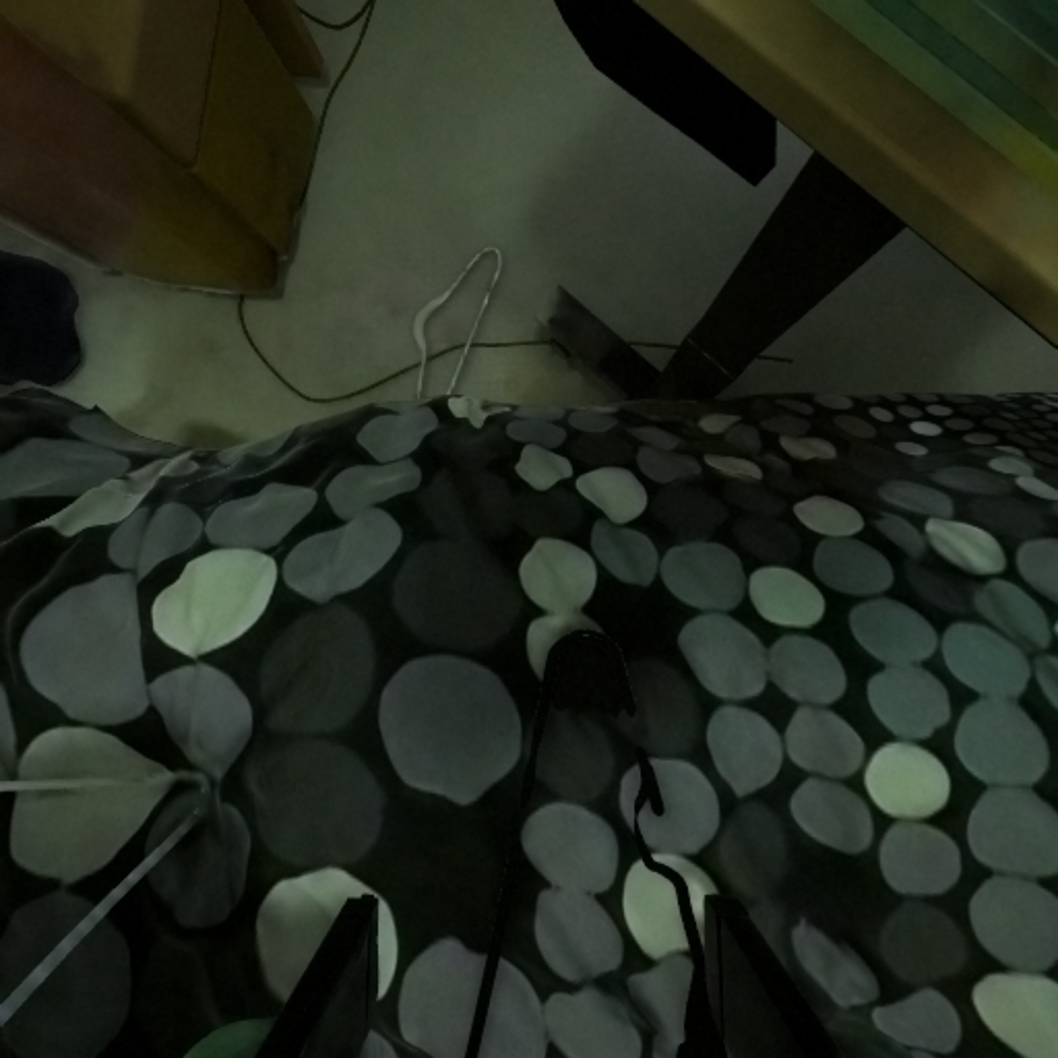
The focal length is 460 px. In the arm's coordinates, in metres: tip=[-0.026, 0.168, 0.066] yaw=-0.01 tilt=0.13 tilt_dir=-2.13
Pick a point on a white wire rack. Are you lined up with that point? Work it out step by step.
White wire rack: at (15, 1005)
Where the gripper would land: (552, 689)
Gap right in the image ≈ -0.206 m
Gap up in the image ≈ -0.095 m
Image right, in the arm's axes = (cos(yaw), sin(yaw)) = (cos(-0.01), sin(-0.01)) = (1.000, -0.010)
Image up, in the arm's axes = (-sin(yaw), cos(yaw)) = (0.010, 1.000)
Move = gap right * image right + gap up * image up = -0.206 * (1.000, -0.010) + (-0.095) * (0.010, 1.000) = (-0.207, -0.093) m
New position = tip + move = (-0.026, 0.168) + (-0.207, -0.093) = (-0.233, 0.075) m
Distance to move = sqrt((-0.207)^2 + (-0.093)^2) = 0.227 m
Lined up (within 0.02 m)? 0.227 >= 0.02, so no
